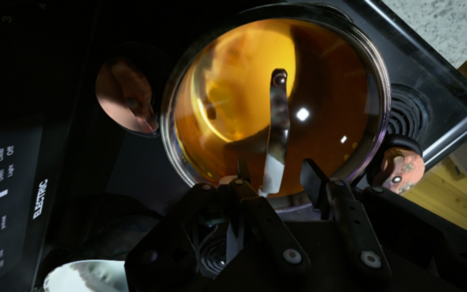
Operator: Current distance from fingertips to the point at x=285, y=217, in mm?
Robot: Approximately 237 mm.
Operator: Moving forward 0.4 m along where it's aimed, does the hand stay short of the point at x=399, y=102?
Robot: no
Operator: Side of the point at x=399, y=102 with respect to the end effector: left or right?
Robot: Right.
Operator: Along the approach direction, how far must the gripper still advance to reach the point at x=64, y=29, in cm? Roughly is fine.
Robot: Estimated 1 cm.
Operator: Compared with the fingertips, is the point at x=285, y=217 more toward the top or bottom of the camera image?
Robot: The point at x=285, y=217 is nearer the bottom of the camera image than the fingertips.
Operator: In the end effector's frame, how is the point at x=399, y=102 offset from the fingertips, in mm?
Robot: The TCP reaches the point at x=399, y=102 after a tool-frame translation of 237 mm to the right, 23 mm up and 193 mm forward.
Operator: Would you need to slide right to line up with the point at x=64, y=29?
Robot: no
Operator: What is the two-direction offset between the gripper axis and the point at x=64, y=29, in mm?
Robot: You'd move 147 mm to the left and 100 mm up.
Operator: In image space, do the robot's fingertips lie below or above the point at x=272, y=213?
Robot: In the picture, the robot's fingertips are above the point at x=272, y=213.
